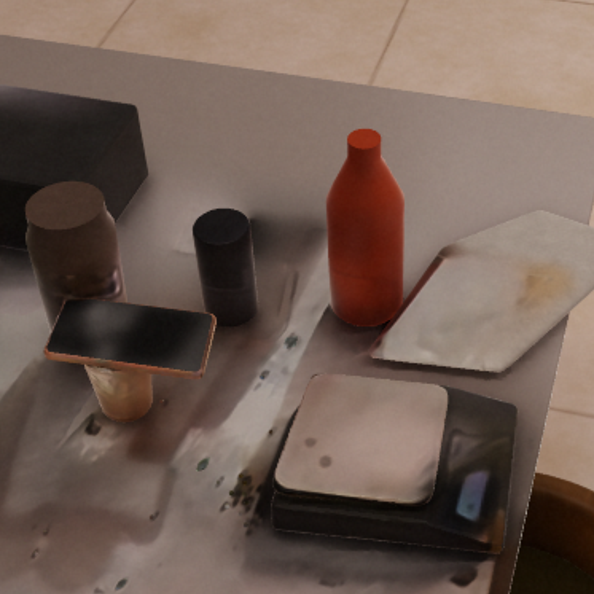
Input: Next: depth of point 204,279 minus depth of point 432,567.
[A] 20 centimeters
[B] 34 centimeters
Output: A
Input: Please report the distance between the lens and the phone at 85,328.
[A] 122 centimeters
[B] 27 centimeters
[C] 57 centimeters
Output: A
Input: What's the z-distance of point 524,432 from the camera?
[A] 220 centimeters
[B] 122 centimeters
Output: B
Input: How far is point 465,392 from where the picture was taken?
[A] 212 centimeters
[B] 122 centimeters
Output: B
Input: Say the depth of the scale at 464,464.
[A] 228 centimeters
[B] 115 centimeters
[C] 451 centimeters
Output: B
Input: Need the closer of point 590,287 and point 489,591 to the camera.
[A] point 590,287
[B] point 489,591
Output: B
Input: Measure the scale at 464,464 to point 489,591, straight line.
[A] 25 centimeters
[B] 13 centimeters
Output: B
